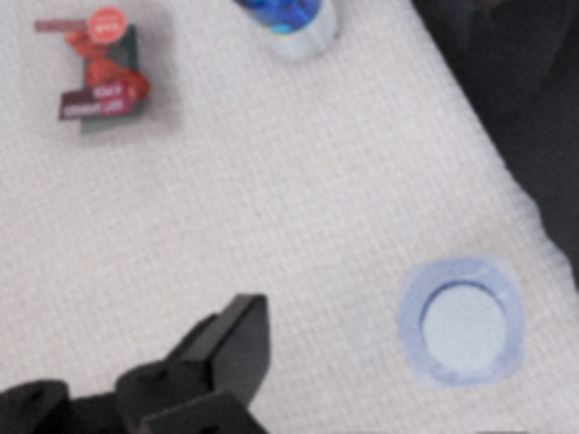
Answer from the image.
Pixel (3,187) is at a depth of 53 cm.
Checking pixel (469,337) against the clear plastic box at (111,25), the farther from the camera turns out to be the clear plastic box at (111,25).
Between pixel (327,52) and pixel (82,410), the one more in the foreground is pixel (82,410).
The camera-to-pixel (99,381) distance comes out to 49 cm.
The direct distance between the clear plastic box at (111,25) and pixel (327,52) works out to 16 cm.
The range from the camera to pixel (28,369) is 51 cm.
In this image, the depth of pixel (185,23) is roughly 50 cm.
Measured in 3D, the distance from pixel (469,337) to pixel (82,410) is 13 cm.
